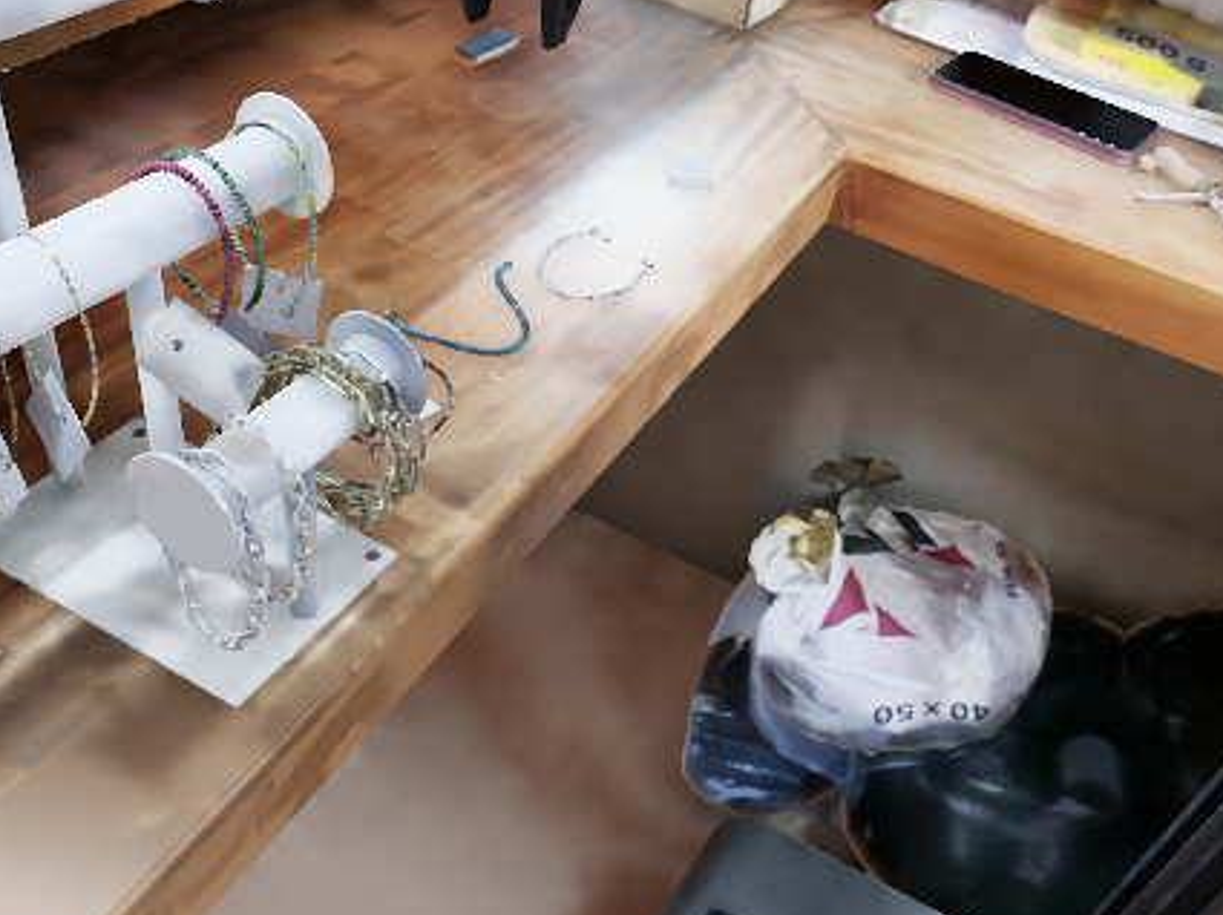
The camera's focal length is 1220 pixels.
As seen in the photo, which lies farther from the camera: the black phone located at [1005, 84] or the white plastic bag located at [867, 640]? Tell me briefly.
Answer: That's the white plastic bag.
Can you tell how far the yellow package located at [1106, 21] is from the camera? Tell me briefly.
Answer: The yellow package located at [1106, 21] sits about 0.967 meters away.
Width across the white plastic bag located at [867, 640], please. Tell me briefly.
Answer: The white plastic bag located at [867, 640]: about 0.324 meters.
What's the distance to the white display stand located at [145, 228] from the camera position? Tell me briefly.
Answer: Somewhere near 0.370 meters.
